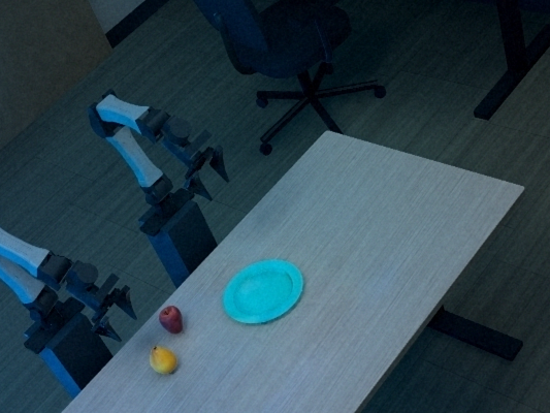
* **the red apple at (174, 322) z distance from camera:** 9.1 ft
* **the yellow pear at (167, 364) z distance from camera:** 8.8 ft
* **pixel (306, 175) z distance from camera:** 10.3 ft
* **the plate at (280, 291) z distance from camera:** 9.2 ft
